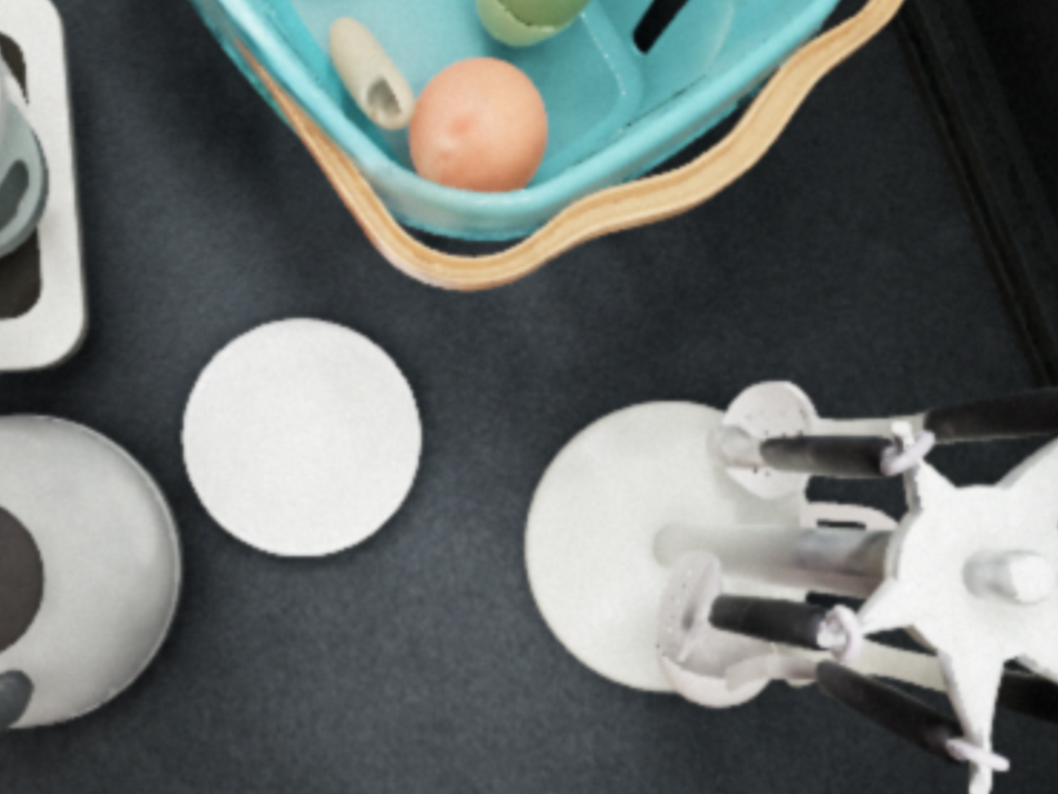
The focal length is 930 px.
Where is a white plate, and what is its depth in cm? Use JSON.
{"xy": [319, 482], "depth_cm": 39.3}
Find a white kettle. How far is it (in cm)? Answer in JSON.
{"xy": [61, 503], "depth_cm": 33.2}
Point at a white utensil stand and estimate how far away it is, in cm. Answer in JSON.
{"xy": [1027, 574], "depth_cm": 17.6}
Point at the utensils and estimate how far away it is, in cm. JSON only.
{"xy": [852, 454], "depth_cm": 20.8}
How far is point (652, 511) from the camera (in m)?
0.387
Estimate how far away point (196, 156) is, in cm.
39.5
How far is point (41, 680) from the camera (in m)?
0.334
